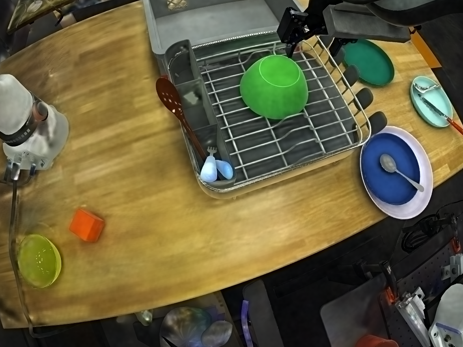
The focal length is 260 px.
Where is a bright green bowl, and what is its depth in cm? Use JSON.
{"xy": [277, 95], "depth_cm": 49.5}
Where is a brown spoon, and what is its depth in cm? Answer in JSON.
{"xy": [171, 98], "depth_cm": 38.6}
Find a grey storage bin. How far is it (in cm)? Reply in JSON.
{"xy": [239, 15], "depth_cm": 70.1}
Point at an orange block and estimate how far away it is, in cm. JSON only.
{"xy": [86, 220], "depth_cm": 44.5}
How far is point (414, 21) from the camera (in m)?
0.16
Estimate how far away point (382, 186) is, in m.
0.56
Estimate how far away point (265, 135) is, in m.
0.54
